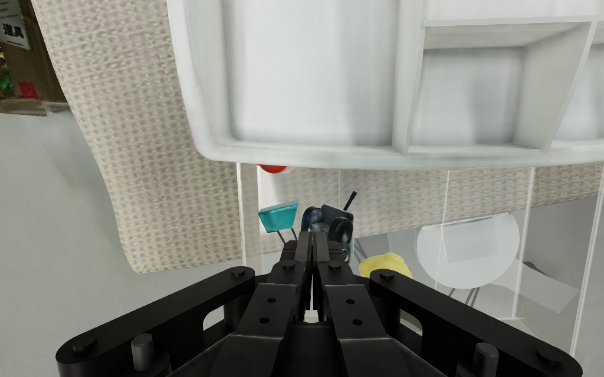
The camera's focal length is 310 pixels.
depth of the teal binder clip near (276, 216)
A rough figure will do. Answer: Roughly 9 inches
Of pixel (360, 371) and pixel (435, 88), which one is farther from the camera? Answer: Pixel (435, 88)
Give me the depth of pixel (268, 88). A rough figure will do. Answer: Roughly 6 inches
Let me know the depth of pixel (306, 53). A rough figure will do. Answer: Roughly 6 inches
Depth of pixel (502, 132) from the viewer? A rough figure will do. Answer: Roughly 6 inches
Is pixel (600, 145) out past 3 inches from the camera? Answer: Yep
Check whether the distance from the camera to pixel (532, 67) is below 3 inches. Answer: Nope
